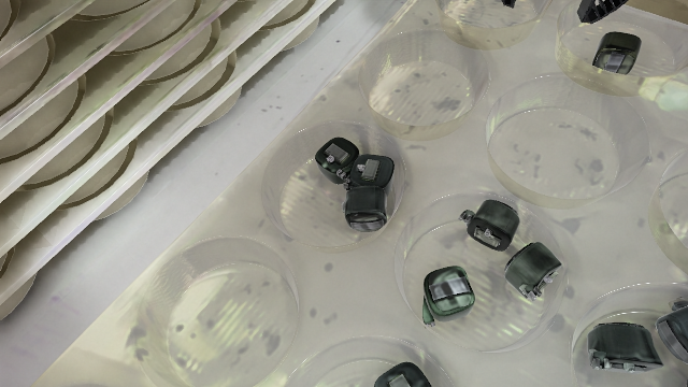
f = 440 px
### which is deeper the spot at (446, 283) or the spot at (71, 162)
Depth comparison of the spot at (446, 283) and the spot at (71, 162): the farther is the spot at (71, 162).

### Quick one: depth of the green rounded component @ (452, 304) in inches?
In camera coordinates, the green rounded component @ (452, 304) has a depth of 10.2 inches.

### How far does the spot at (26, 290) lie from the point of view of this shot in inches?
The spot at (26, 290) lies at roughly 13.2 inches from the camera.

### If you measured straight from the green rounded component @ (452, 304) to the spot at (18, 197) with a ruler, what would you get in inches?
The Euclidean distance from the green rounded component @ (452, 304) to the spot at (18, 197) measures 11.8 inches.

